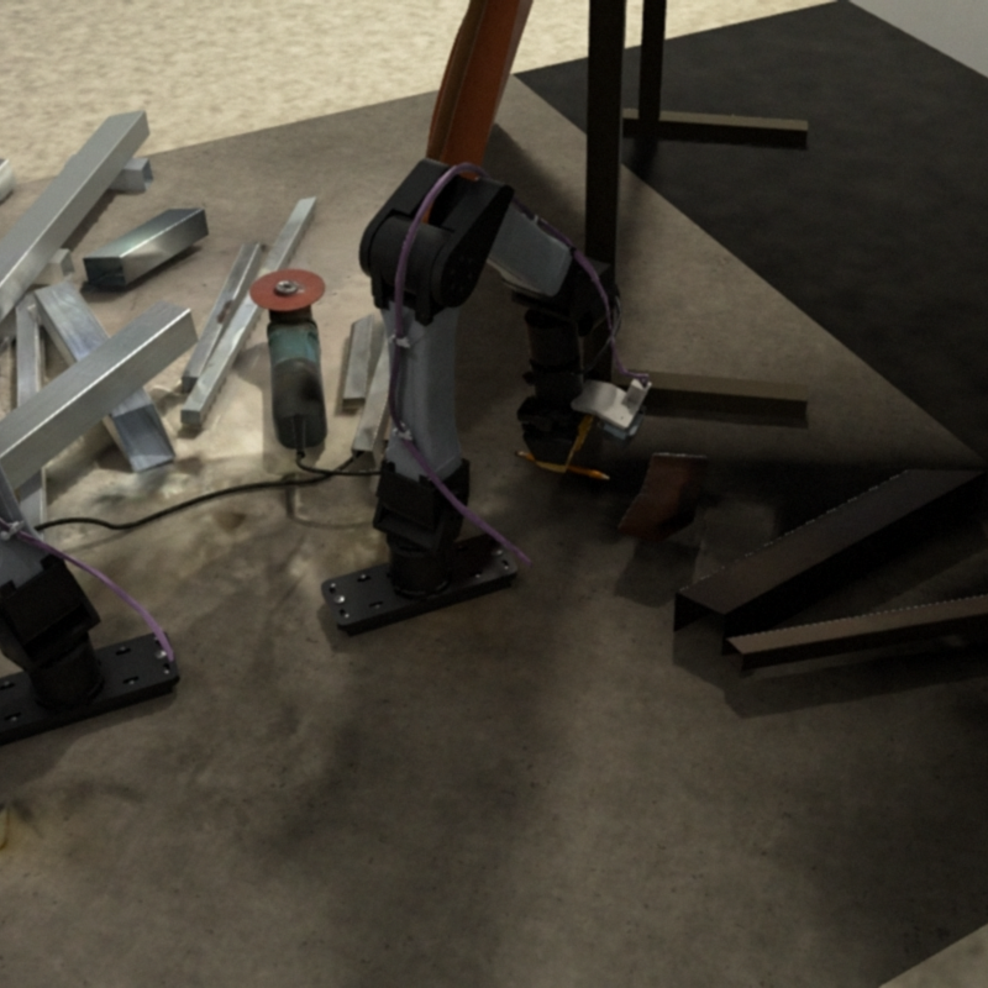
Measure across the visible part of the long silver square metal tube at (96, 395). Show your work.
Real size ≈ 6.7 cm
Edges: (73, 365), (110, 412)
Size in pixels = √((110 − 73)² + (412 − 365)²) = 60 px
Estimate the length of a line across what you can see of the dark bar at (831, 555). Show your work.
Real size ≈ 8.0 cm
Edges: (813, 520), (848, 585)
Size in pixels = √((848 − 813)² + (585 − 520)²) = 74 px
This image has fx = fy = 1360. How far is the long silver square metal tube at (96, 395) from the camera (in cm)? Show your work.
Distance = focal length × real size ÷ size in pixels = 1360 × 6.7 ÷ 60 = 151.9 cm
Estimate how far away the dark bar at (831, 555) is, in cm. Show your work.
Distance = focal length × real size ÷ size in pixels = 1360 × 8.0 ÷ 74 = 147.0 cm
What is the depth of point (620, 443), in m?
1.513
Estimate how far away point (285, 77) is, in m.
2.401
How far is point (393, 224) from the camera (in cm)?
120.2
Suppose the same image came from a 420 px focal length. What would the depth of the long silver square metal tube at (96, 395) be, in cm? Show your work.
Distance = focal length × real size ÷ size in pixels = 420 × 6.7 ÷ 60 = 46.9 cm
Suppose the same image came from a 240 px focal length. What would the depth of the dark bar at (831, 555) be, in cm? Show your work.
Distance = focal length × real size ÷ size in pixels = 240 × 8.0 ÷ 74 = 25.9 cm
